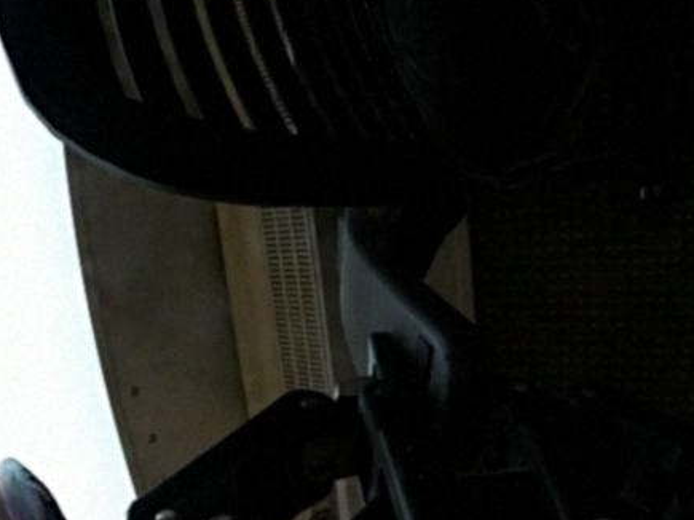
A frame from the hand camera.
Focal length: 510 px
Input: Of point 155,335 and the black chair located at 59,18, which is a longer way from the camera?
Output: point 155,335
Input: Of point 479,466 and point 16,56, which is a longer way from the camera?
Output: point 479,466
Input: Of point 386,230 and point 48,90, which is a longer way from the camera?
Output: point 386,230
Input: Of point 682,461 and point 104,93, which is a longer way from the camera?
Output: point 104,93
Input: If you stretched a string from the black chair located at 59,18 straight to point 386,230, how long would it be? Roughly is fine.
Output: 20 centimeters
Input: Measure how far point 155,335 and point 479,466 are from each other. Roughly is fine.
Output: 83 centimeters
